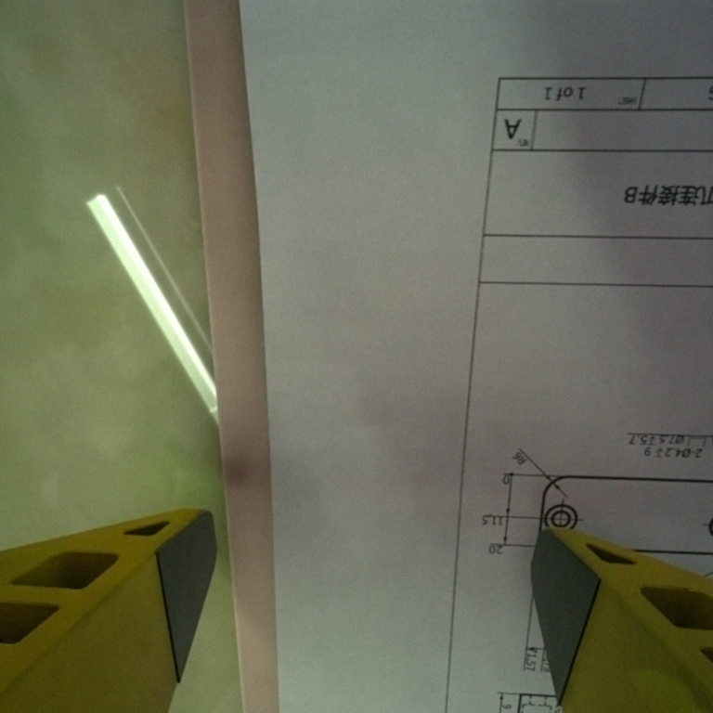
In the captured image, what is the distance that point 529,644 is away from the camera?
112 millimetres

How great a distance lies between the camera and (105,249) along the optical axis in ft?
0.322

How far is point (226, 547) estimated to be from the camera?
11.4cm

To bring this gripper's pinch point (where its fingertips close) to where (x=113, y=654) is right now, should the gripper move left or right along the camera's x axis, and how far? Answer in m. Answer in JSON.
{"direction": "left", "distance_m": 0.035}

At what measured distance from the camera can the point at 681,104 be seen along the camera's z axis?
0.077 m

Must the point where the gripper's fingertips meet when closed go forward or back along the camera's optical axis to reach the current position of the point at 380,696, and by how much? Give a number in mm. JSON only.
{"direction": "forward", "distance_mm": 23}

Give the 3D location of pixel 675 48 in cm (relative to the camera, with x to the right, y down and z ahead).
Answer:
(5.1, -4.9, 7.4)

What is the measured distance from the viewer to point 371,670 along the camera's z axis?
4.56 inches

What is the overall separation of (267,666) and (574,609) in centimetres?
8.2

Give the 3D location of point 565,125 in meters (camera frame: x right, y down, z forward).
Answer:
(0.036, -0.039, 0.079)

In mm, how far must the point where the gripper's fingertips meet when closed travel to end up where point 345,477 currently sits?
14

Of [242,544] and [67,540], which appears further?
[242,544]

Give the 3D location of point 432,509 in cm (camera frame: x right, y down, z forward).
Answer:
(1.7, 3.4, 10.5)

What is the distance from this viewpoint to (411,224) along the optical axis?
0.087 metres

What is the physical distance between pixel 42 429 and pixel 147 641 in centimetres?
6.2

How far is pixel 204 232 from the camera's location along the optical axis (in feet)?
0.308

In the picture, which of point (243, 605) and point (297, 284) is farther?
point (243, 605)

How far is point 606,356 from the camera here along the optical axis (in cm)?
9.3

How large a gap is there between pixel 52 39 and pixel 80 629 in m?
0.102

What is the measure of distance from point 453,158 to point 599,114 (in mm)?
25

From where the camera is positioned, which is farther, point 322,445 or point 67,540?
point 322,445

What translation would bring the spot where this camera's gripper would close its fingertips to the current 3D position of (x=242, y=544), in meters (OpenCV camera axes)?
(-0.030, 0.008, 0.016)

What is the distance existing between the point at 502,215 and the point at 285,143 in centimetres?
4.1

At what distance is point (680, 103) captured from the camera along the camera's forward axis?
77 millimetres

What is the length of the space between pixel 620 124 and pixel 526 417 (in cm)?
5.6
